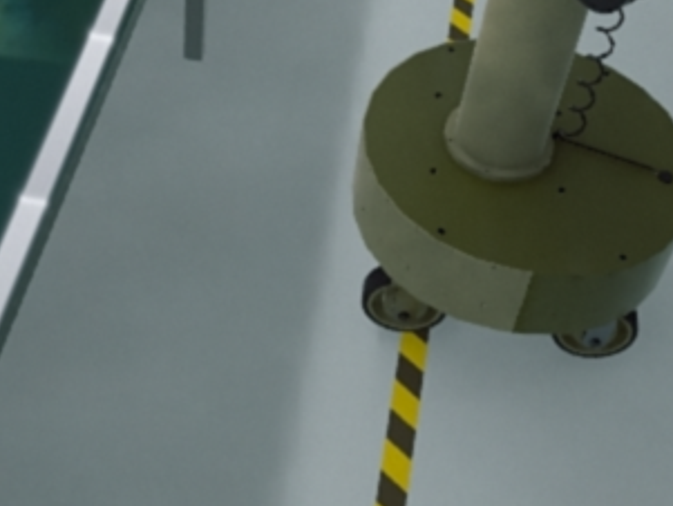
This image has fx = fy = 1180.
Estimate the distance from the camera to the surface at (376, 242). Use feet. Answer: Around 7 feet.
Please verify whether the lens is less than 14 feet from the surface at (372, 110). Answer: Yes.
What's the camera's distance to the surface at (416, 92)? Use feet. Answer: Around 7 feet.
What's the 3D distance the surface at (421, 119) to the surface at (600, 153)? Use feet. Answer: Around 1 foot.
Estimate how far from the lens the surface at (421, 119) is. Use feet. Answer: Around 7 feet.
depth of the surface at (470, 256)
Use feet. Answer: Around 6 feet.
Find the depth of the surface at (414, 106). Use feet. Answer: Around 7 feet.
